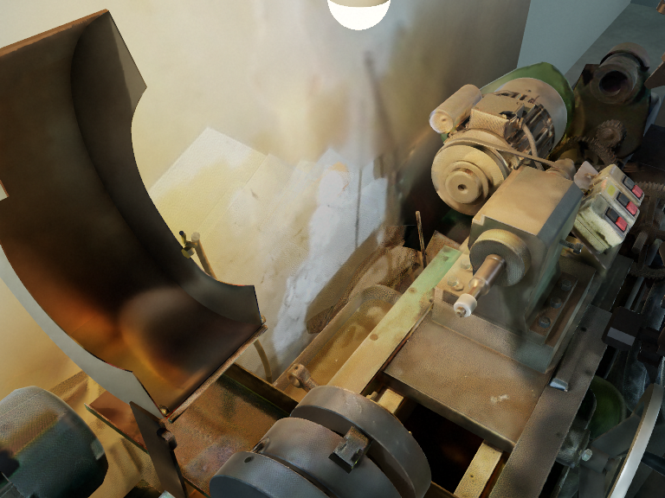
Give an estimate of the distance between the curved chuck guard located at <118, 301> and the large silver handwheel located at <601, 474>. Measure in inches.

28.8 in

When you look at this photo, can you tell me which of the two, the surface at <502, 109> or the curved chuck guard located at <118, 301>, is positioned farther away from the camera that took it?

the surface at <502, 109>

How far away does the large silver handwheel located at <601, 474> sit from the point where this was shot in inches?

35.2 in

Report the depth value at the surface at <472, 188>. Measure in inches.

38.5 in

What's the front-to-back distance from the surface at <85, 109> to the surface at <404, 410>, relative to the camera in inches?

14.5 in

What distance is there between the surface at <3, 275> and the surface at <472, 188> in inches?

26.8 in

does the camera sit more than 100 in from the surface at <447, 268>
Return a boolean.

false

